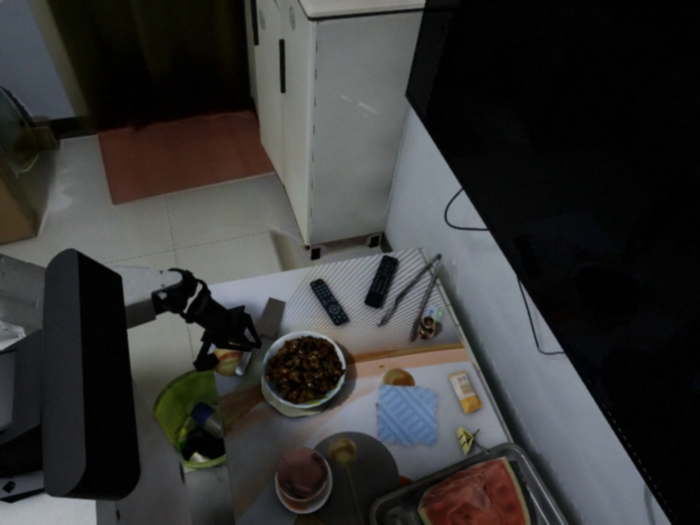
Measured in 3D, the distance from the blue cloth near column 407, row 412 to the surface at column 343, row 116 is 0.9 meters.
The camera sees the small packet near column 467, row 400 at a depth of 1.2 meters.
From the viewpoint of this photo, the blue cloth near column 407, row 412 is 1.1 meters away.
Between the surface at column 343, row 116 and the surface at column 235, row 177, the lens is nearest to the surface at column 343, row 116.
